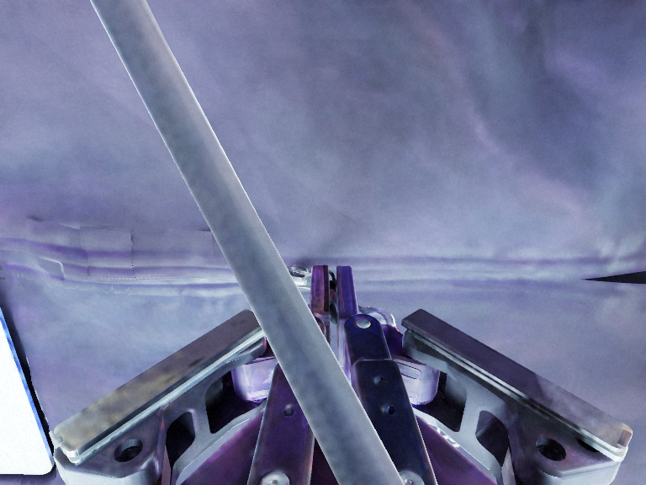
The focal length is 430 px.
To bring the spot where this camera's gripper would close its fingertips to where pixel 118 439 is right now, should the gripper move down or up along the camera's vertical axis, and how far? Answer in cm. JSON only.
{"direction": "down", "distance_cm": 2.6}

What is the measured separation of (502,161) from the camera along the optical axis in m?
0.17

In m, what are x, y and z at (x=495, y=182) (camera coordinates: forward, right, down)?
(0.174, 0.069, -0.024)

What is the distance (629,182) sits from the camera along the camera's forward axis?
184 mm

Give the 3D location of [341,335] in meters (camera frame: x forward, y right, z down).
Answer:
(0.146, 0.006, 0.031)

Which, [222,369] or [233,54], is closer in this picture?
[222,369]

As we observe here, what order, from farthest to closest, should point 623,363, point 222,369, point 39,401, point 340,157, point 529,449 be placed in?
point 39,401 > point 623,363 > point 340,157 > point 222,369 > point 529,449

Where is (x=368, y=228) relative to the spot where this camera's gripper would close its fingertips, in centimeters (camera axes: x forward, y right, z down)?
(0.9, 1.7, -2.4)

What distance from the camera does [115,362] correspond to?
0.23 m

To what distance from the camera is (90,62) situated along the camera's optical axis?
158 mm

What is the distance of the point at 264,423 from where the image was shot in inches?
3.76

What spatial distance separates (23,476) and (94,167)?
200 mm

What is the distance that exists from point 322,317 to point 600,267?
142 millimetres

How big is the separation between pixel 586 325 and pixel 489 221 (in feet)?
0.26

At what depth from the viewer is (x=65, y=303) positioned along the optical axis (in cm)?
21.0

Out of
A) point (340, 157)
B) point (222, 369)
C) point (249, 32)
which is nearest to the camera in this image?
point (222, 369)

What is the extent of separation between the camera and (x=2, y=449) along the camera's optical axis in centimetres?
24.4

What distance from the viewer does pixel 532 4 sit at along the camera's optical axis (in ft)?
0.49

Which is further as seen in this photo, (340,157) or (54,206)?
(54,206)

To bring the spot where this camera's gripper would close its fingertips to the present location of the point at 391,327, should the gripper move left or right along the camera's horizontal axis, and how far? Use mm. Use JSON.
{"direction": "right", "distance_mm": 19}

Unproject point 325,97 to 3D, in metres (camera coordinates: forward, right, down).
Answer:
(0.150, 0.001, -0.050)

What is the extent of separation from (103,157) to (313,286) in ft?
0.34

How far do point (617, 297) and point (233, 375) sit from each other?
184 mm

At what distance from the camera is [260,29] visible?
0.14 m

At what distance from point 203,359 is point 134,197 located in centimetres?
9.7

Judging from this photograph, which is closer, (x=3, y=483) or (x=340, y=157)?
(x=340, y=157)

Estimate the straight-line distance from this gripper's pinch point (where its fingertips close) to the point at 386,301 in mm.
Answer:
43
